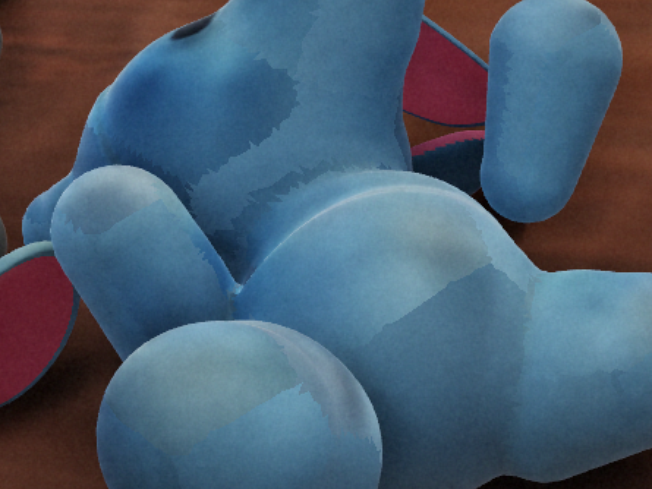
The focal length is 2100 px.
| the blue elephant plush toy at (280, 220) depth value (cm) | 20.3 |
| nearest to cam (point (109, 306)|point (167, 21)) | point (109, 306) |
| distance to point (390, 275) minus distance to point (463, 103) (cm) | -5.5 |
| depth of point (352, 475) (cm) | 17.5 |
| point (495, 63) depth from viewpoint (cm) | 20.9 |
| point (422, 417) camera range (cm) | 18.5 |
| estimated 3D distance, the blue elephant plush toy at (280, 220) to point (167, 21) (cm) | 9.3 |
